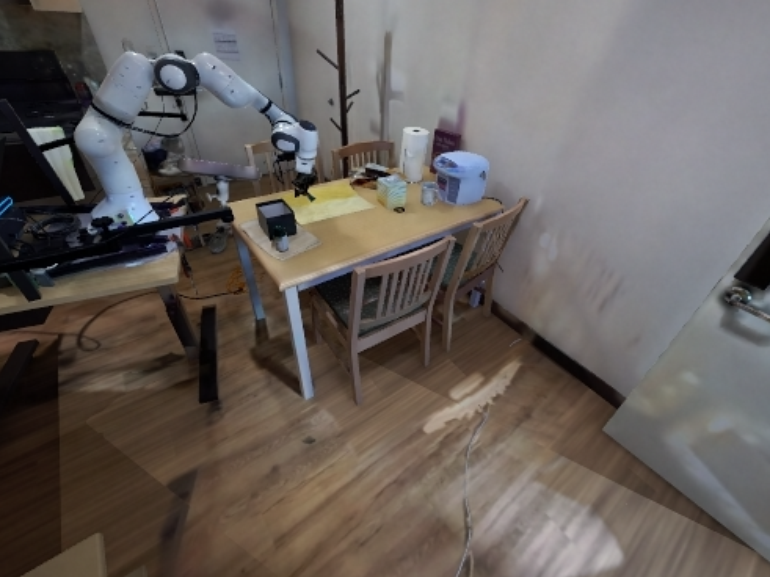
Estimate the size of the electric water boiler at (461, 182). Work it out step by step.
Physical size ≈ 27.7 cm
Edge pixels: (461, 152), (461, 205)
Size in the image = 205 - 152 = 53 px
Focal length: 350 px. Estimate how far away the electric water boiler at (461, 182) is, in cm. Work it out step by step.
Depth = focal length × physical size / size in the image = 350 × 27.7 / 53 = 182.9 cm
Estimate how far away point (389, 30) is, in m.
2.29
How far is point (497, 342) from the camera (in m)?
2.17
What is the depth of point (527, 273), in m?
2.04
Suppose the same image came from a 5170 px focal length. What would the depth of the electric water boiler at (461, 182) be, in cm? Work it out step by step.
Depth = focal length × physical size / size in the image = 5170 × 27.7 / 53 = 2702.1 cm
